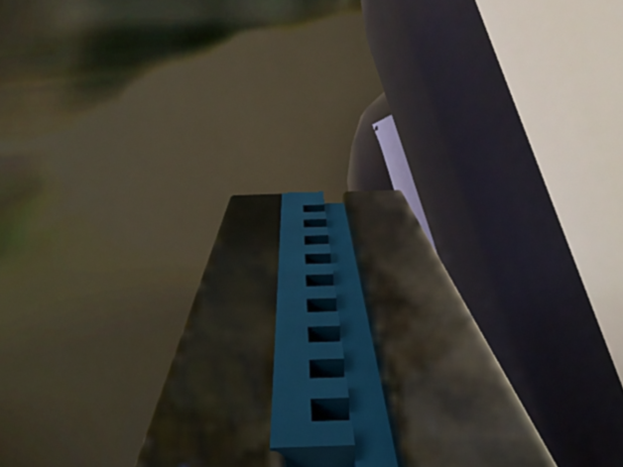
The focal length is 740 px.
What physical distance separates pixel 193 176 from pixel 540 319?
13.6 centimetres

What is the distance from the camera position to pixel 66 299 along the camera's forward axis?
8.16 inches

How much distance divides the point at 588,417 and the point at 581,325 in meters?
0.01

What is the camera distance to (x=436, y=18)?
115 millimetres

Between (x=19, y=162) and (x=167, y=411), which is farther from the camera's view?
(x=19, y=162)

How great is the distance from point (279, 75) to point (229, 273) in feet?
0.59

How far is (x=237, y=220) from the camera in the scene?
0.07 metres

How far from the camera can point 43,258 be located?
211mm

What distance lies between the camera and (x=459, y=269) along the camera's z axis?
0.13 meters

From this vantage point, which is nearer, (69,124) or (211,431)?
(211,431)

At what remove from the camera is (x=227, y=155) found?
220 mm

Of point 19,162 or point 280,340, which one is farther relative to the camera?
point 19,162

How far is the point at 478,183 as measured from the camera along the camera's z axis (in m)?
0.11

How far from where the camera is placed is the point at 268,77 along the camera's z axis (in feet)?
0.75

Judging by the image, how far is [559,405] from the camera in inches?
3.95

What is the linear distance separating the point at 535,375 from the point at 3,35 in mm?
199

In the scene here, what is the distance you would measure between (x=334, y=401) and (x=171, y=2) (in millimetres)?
218

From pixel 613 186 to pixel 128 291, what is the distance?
0.472 ft

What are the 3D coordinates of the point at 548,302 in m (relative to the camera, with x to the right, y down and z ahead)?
(0.032, 0.010, 0.101)

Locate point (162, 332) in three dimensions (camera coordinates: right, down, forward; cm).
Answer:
(-4.2, 2.8, 20.5)

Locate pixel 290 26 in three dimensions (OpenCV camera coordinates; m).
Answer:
(-0.007, -0.065, 0.233)
